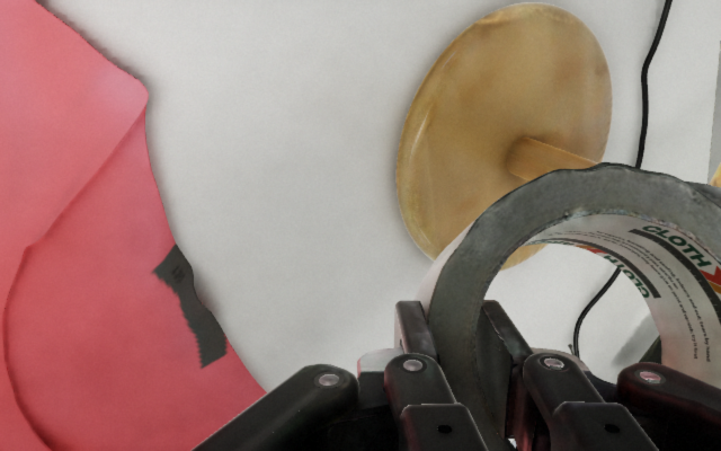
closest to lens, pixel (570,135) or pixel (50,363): Pixel (50,363).
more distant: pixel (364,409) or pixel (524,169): Pixel (524,169).
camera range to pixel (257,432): 10.2 cm.
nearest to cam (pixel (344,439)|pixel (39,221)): Pixel (344,439).
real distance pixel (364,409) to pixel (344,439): 0.7 cm.
